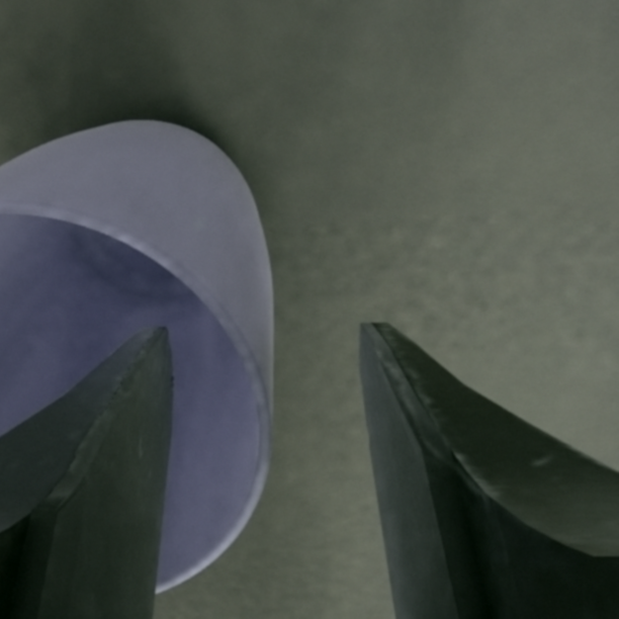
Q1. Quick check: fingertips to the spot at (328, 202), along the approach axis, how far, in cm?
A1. The spot at (328, 202): 8.0 centimetres.

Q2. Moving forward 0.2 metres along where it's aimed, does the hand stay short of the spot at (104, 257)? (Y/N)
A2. N

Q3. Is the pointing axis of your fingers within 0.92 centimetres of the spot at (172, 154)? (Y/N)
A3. N

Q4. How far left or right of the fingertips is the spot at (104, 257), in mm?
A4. Approximately 42 millimetres to the left.

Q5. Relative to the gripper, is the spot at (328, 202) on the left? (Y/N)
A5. N

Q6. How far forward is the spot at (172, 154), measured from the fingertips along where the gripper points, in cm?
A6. It's 4.8 centimetres.

